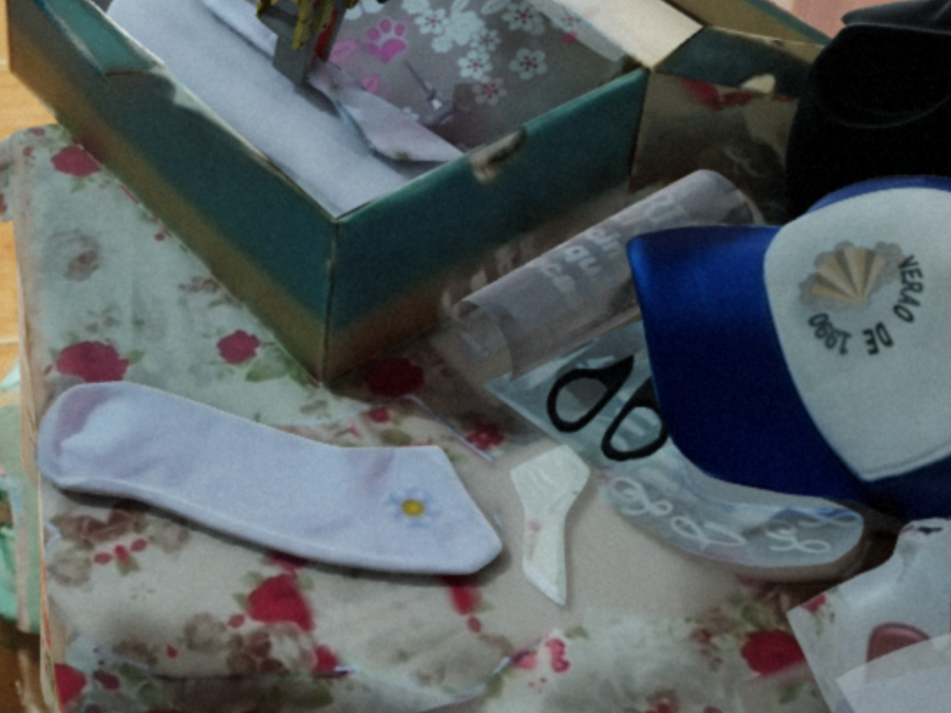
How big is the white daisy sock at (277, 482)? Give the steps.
True size ≈ 25.2 cm
Opposite edges: (36, 432), (492, 528)
Size in the image = sqrt((492 - 36)^2 + (528 - 432)^2) = 466 px
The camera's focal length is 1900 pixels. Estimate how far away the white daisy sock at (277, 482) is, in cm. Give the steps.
Distance = focal length * true size / size in the image = 1900 * 25.2 / 466 = 102.7 cm
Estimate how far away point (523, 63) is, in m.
1.158
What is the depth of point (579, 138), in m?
1.111
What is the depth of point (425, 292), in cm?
110.1
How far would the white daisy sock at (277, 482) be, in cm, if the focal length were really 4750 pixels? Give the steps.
Distance = focal length * true size / size in the image = 4750 * 25.2 / 466 = 256.9 cm
